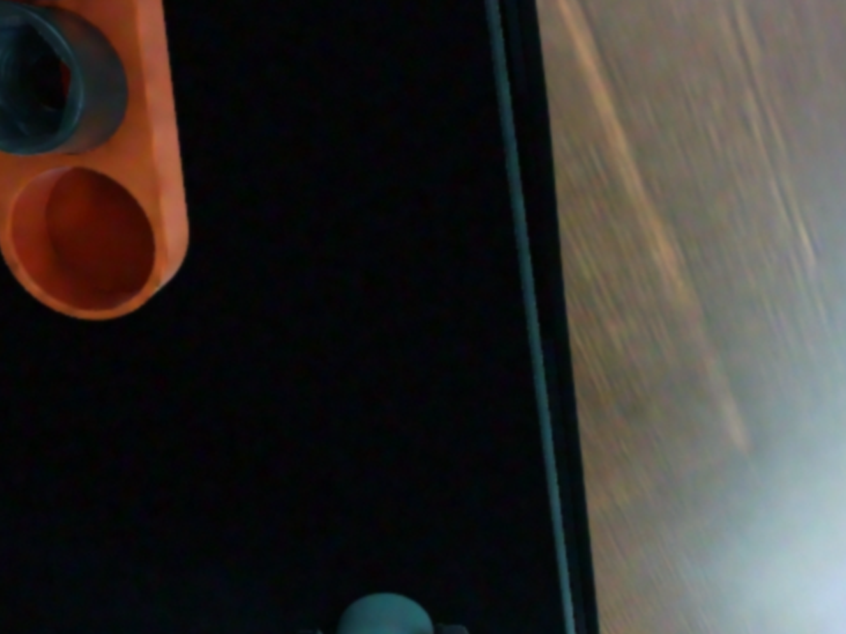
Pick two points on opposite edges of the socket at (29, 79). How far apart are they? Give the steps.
Actual span ≈ 1.3 cm
Endpoints: (29, 5), (29, 154)
Span in the image = 154 − 5 = 149 px
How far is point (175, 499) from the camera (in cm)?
11.8
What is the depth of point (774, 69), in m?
0.183
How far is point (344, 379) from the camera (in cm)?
11.2
